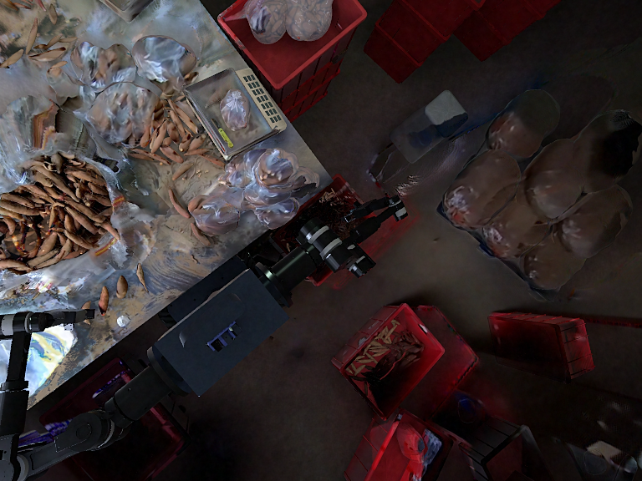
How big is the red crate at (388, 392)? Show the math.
True span ≈ 60.6 cm
Edges: (356, 391), (423, 323)
Span in the image = √((423 - 356)² + (391 - 323)²) = 95 px
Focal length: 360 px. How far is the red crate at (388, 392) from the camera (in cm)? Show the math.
Distance from the camera = focal length × true span / span in the image = 360 × 60.6 / 95 = 229.6 cm
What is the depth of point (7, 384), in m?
0.946
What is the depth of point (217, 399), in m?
2.228
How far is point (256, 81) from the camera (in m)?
1.655
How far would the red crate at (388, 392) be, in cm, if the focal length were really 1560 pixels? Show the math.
Distance from the camera = focal length × true span / span in the image = 1560 × 60.6 / 95 = 995.1 cm
